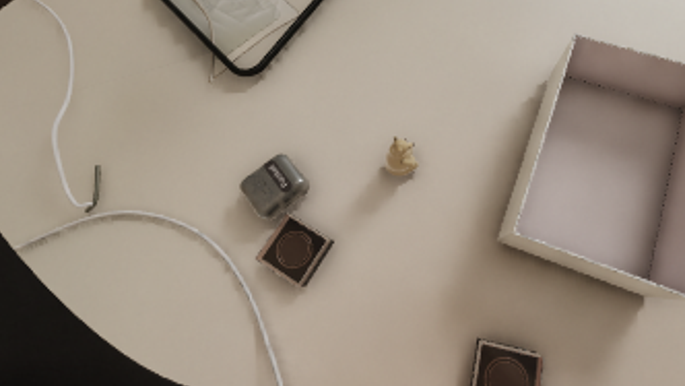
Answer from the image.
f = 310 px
i need the depth for the beige bear figurine at (403, 149)
Use mm. 223 mm
What is the Euclidean distance between the grey case at (287, 178) and the white bin at (644, 124), in mm? 301 mm
Estimate the camera's range to the white bin at (644, 124). Use mm. 206 mm
